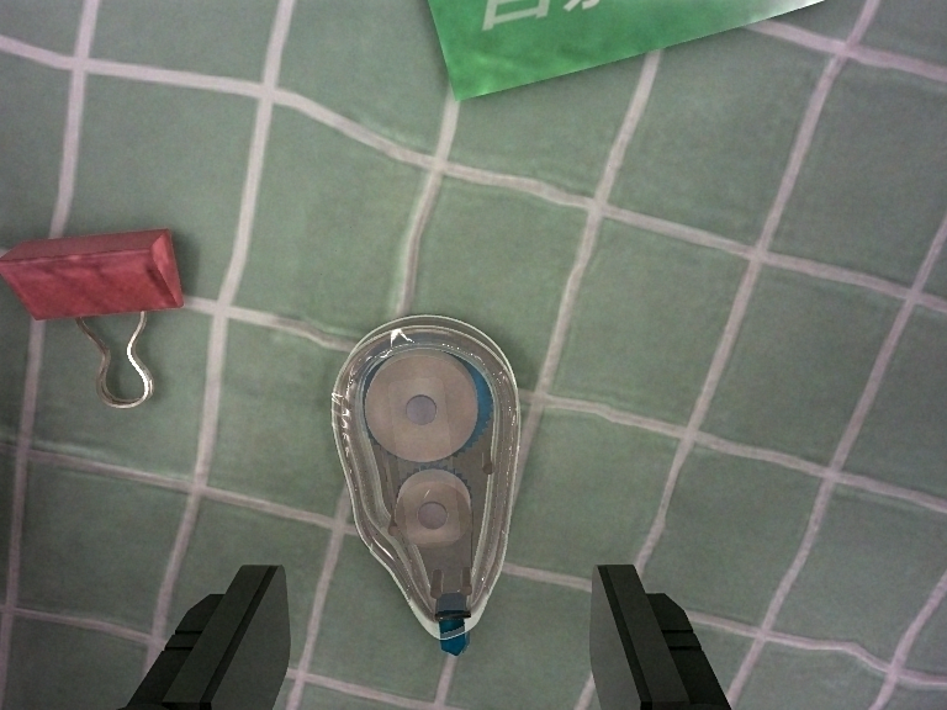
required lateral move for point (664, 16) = Right
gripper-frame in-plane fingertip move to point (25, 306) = Left: 9.5 cm / up: 4.8 cm
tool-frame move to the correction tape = Left: 1.1 cm / up: 1.2 cm / forward: 4.1 cm
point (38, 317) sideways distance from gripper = Left: 9.4 cm
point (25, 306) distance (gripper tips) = 11.7 cm
